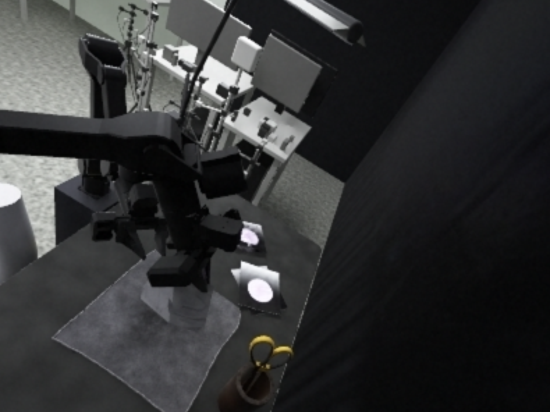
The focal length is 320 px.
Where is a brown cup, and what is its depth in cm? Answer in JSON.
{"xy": [236, 400], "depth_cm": 60.6}
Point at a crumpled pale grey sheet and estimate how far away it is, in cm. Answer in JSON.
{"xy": [194, 309], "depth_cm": 57.2}
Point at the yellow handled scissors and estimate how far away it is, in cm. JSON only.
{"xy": [269, 355], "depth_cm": 59.8}
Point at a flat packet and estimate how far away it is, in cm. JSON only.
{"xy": [266, 291], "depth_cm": 92.9}
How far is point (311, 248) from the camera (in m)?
1.178
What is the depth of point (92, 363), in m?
0.625
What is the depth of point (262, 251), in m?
1.032
